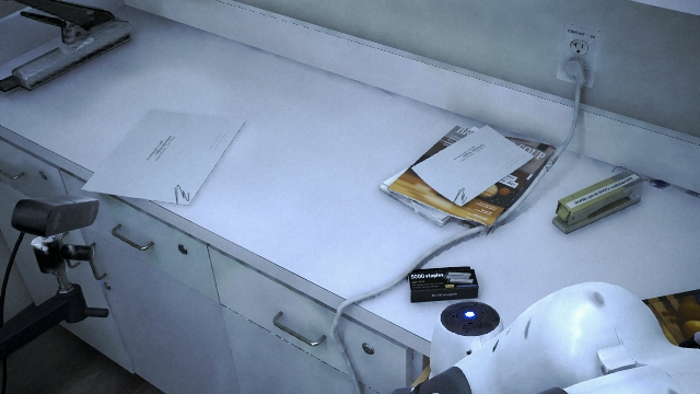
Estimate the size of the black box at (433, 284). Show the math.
Actual size ≈ 11.3 cm
Opposite edges: (408, 286), (477, 281)
Size in pixels = √((477 - 408)² + (286 - 281)²) = 69 px
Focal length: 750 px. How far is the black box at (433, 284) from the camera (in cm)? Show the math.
Depth = focal length × actual size / size in pixels = 750 × 11.3 / 69 = 122.8 cm
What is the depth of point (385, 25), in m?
1.658
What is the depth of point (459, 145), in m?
1.502
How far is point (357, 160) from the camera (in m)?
1.528
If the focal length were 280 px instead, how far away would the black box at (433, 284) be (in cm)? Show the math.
Depth = focal length × actual size / size in pixels = 280 × 11.3 / 69 = 45.9 cm
